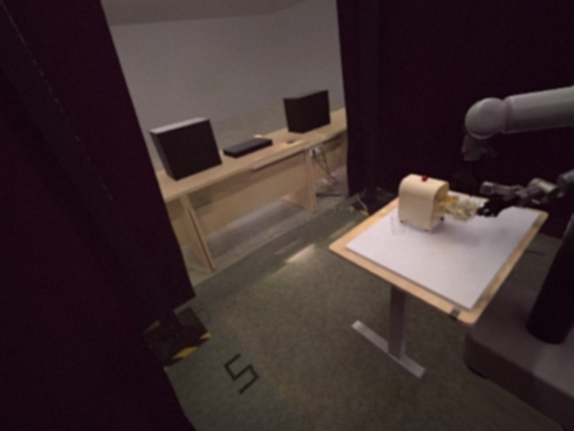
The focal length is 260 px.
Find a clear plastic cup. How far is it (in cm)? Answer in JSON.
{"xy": [398, 221], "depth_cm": 113.0}
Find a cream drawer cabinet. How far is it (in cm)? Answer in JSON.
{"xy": [424, 191], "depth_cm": 109.1}
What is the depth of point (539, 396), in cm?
103.6
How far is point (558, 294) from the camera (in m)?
0.992
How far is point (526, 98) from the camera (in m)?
0.600
